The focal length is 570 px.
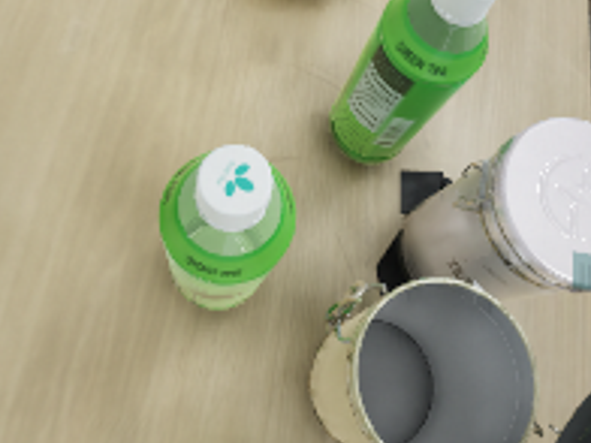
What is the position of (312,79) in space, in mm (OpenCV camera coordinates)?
(15, -122, 469)

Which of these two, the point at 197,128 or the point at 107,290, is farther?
the point at 197,128

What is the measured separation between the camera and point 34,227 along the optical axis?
1.349 feet

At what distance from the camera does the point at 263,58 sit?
0.466 m

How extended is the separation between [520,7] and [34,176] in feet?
1.473

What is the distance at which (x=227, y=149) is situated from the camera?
0.226 m

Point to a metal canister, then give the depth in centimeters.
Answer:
(444, 399), 39.3 centimeters

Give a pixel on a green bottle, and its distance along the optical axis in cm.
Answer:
(197, 251), 25.8 cm

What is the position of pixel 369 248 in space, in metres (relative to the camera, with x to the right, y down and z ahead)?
(0.058, 0.017, 0.445)

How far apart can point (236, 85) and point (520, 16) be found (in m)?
0.281

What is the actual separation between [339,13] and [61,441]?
0.385 metres

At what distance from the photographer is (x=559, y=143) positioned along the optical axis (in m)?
0.296

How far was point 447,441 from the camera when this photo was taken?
0.349 metres

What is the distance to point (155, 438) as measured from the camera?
0.396 metres

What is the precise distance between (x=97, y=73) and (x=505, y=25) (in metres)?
0.364

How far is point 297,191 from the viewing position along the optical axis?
44.6 cm

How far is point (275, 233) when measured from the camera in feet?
0.865
